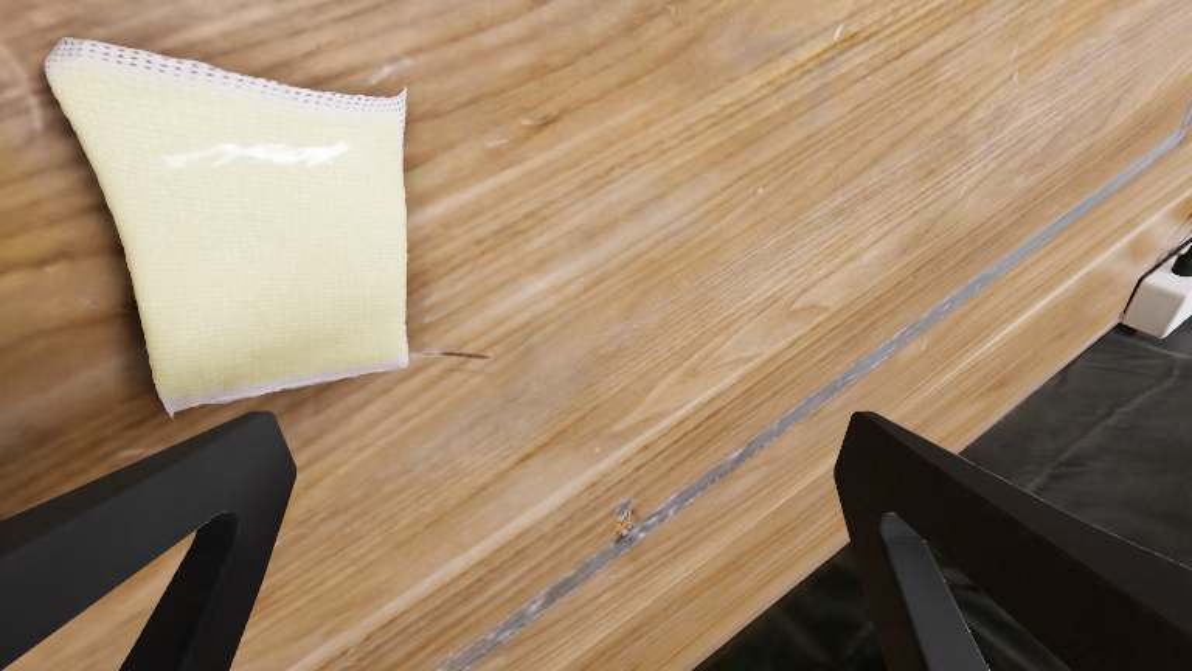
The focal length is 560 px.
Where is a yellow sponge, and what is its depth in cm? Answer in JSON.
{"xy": [253, 185], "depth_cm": 14.9}
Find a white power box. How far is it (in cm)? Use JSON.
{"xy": [1163, 292], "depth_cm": 63.6}
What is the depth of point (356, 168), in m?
0.163
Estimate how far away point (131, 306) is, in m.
0.166
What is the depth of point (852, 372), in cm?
41.0
